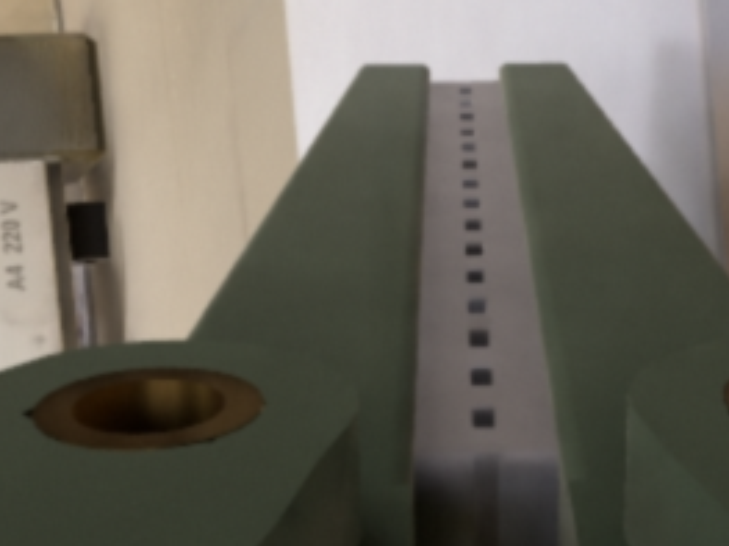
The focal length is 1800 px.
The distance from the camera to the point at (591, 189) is 87 mm.
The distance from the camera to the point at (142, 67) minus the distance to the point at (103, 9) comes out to -93 mm.
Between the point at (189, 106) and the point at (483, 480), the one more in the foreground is the point at (483, 480).
